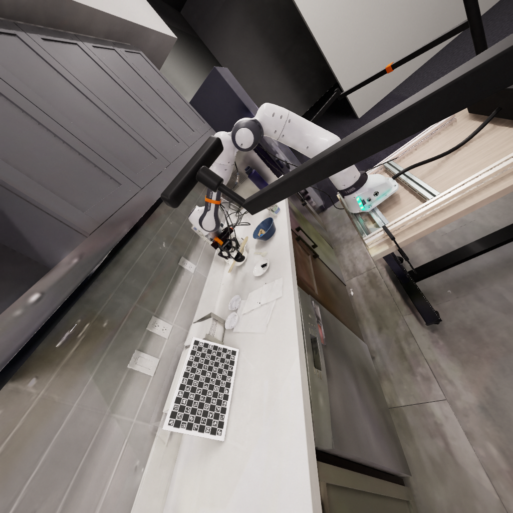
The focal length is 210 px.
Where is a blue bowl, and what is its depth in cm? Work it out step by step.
Location: (269, 225)
Endpoints: (256, 239), (274, 221)
Size in pixels = √((274 - 256)² + (239 - 221)²) = 25 px
Physical size ≈ 15.7 cm
Depth = focal length × physical size / size in pixels = 210 × 15.7 / 25 = 131.9 cm
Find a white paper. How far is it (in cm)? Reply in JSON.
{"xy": [268, 294], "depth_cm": 102.1}
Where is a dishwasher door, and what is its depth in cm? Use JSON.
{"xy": [347, 360], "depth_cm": 96.9}
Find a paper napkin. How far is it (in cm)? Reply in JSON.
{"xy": [251, 319], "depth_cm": 100.4}
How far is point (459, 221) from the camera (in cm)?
146.0
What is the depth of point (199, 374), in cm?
81.7
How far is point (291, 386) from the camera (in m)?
0.664
